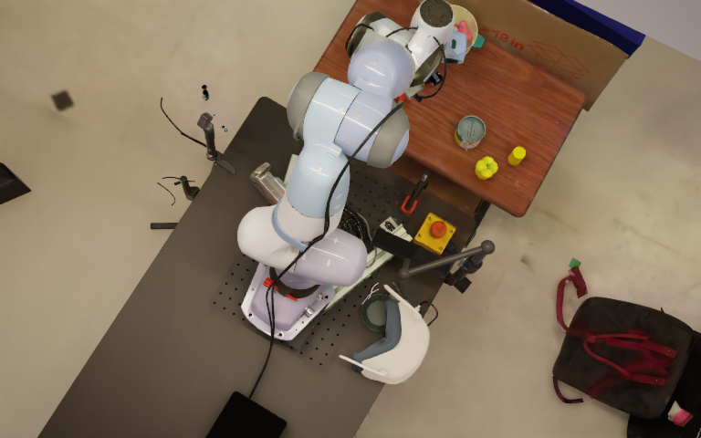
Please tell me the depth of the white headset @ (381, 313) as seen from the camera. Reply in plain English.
Along the camera's viewing axis, the white headset @ (381, 313) is 2.38 m out.

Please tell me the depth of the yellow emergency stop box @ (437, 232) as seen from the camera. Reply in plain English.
Along the camera's viewing axis, the yellow emergency stop box @ (437, 232) is 2.32 m out.

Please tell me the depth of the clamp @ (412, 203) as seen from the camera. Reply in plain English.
Along the camera's viewing axis, the clamp @ (412, 203) is 2.41 m out.

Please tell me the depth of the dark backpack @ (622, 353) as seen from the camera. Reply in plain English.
Along the camera's viewing axis, the dark backpack @ (622, 353) is 2.92 m out.

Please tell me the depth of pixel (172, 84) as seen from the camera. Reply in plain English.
Along the camera's viewing axis, pixel (172, 84) is 3.21 m out.

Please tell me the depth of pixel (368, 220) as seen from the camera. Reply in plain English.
Along the camera's viewing axis, pixel (368, 220) is 2.41 m out.

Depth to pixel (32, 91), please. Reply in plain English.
In camera coordinates, pixel (32, 91) has a depth of 3.18 m.

